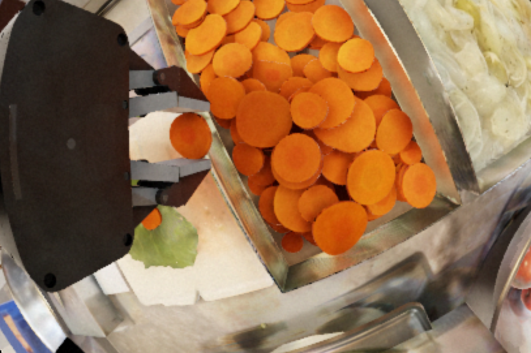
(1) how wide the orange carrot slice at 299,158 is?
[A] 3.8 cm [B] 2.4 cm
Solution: [A] 3.8 cm
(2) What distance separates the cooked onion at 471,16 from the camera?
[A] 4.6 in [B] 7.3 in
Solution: [B] 7.3 in
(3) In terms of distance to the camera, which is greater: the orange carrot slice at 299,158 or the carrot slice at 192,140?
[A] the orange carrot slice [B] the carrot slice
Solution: [A] the orange carrot slice
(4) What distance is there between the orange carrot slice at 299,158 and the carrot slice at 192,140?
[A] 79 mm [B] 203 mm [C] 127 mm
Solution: [A] 79 mm
